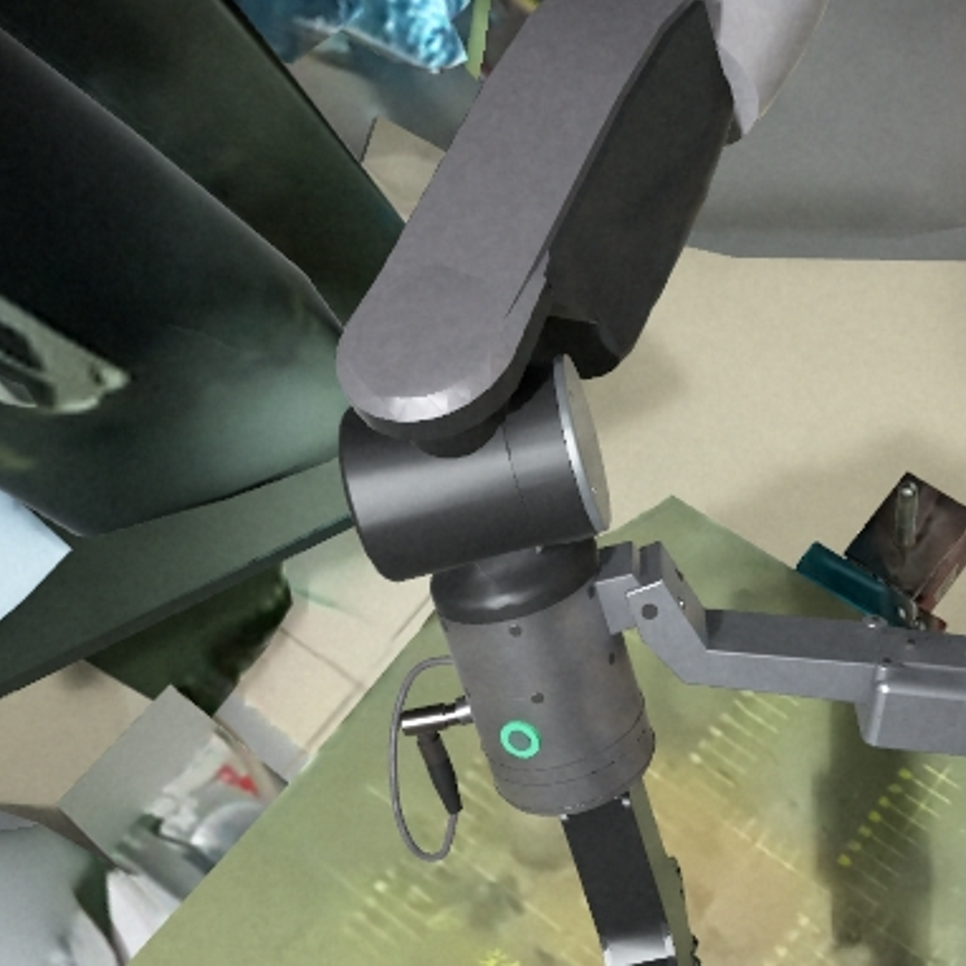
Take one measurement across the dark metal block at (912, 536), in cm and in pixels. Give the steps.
Actual size ≈ 6.5 cm
Opposite edges: (875, 511), (962, 570)
Apparent size = √((962 − 875)² + (570 − 511)²) = 105 px
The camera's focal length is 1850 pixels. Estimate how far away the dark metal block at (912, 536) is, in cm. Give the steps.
Distance = focal length × actual size / apparent size = 1850 × 6.5 / 105 = 114.5 cm
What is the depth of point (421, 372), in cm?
54.3
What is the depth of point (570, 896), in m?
0.991
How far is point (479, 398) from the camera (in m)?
0.540
